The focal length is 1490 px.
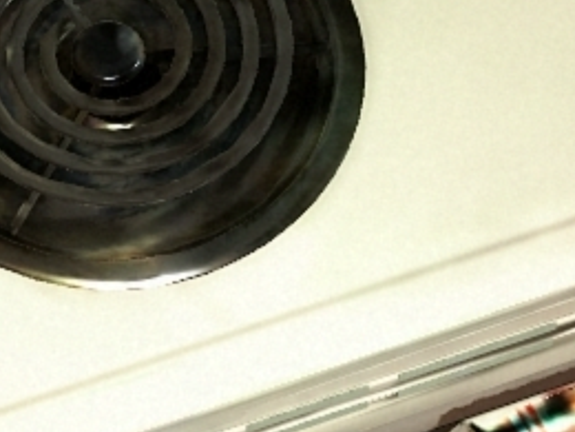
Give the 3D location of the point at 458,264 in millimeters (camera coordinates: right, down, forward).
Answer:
(75, 22, 660)

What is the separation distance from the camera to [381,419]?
0.74 meters

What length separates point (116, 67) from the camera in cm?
68.9

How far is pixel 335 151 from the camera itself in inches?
26.90

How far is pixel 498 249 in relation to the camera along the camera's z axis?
0.67 m

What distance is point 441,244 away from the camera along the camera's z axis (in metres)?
0.67

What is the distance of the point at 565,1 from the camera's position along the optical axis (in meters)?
0.73

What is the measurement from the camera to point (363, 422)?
2.409 feet

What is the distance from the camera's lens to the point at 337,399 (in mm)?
685

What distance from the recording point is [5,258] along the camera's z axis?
0.65 meters
